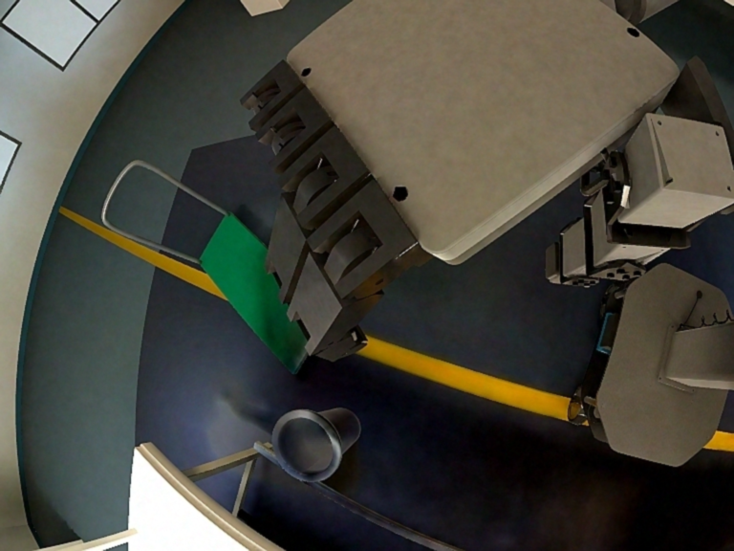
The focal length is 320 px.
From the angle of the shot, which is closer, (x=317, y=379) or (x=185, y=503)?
(x=185, y=503)

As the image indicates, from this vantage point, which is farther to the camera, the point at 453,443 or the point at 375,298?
the point at 453,443

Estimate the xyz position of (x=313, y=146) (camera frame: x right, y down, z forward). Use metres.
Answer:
(-0.020, -0.047, 0.110)

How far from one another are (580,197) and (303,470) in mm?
1617

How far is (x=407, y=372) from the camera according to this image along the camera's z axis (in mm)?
1288

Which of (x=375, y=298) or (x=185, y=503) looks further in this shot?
(x=185, y=503)

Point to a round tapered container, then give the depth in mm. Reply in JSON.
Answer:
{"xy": [311, 431], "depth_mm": 1225}

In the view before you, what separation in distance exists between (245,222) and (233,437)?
1.198m

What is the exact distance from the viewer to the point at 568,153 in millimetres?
76

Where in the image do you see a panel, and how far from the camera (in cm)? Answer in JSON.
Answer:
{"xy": [229, 250], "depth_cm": 159.9}

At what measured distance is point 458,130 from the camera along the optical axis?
91 mm

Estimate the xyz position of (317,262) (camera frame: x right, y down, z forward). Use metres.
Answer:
(-0.018, -0.005, 0.115)

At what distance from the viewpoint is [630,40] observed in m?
0.064

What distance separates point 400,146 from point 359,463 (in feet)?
4.724

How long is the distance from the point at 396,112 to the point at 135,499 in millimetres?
1223

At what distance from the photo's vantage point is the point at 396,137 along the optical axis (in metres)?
0.100

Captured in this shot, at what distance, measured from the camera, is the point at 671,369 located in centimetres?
59.7

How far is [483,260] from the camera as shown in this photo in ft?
4.264

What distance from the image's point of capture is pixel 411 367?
4.222ft
